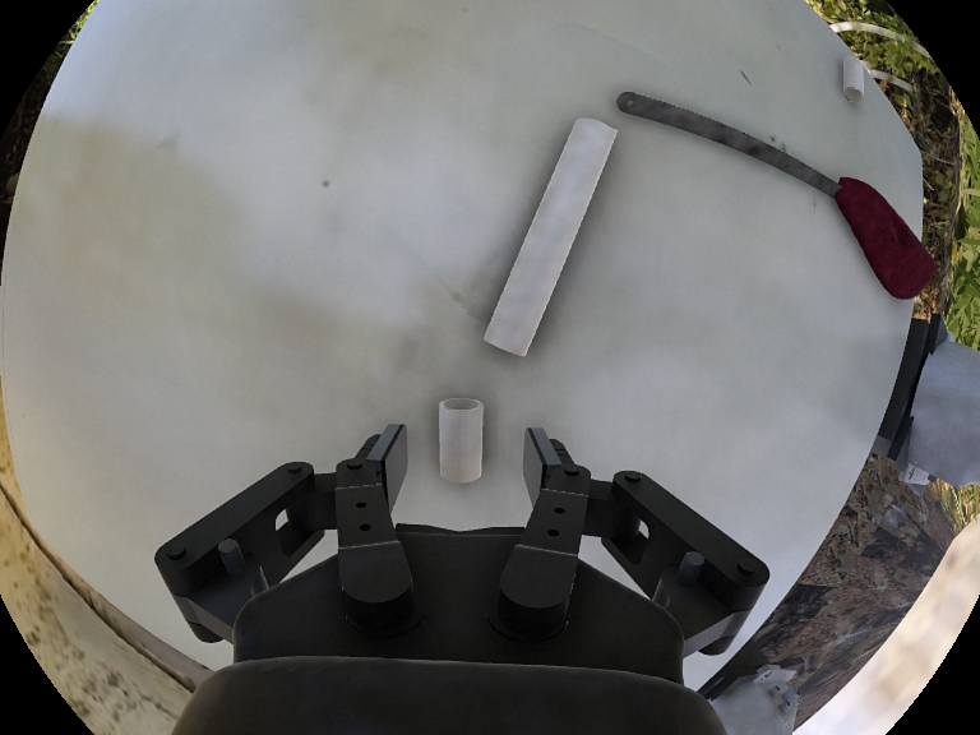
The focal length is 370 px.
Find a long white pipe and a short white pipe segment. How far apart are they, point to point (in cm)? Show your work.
Long white pipe: pixel (550, 248), depth: about 14.1 cm
Short white pipe segment: pixel (465, 415), depth: about 15.4 cm
Gap across the image: about 7.5 cm
Depth gap = 15.4 - 14.1 = 1.3 cm
Distance = sqrt(gap across the image^2 + depth gap^2) = sqrt(7.5^2 + 1.3^2) = 7.6 cm
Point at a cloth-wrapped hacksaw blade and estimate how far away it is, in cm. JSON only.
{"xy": [870, 217], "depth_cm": 14.7}
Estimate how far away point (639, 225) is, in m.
0.160
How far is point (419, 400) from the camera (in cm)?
17.0
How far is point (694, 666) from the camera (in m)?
0.244
